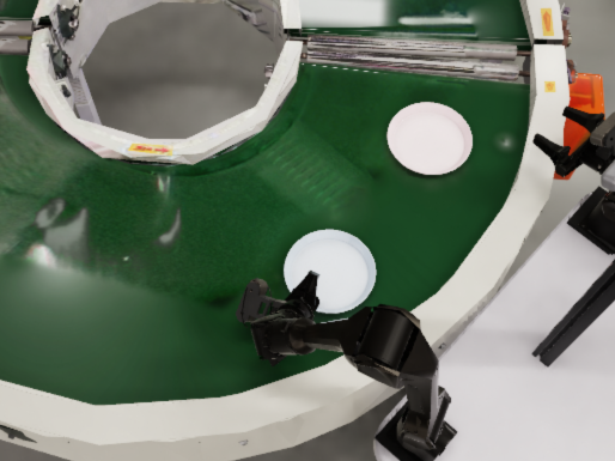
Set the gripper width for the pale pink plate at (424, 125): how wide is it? 0.6 ft
